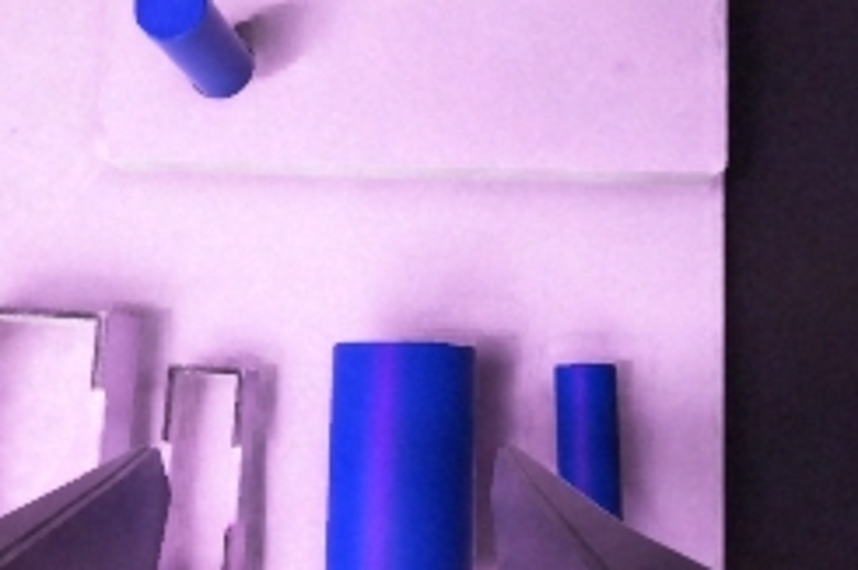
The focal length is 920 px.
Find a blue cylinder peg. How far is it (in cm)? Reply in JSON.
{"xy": [197, 33], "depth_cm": 19.0}
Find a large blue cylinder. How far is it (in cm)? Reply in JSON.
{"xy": [393, 463], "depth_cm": 18.7}
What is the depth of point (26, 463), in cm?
22.8
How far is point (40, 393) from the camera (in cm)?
23.1
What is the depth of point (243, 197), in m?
0.23
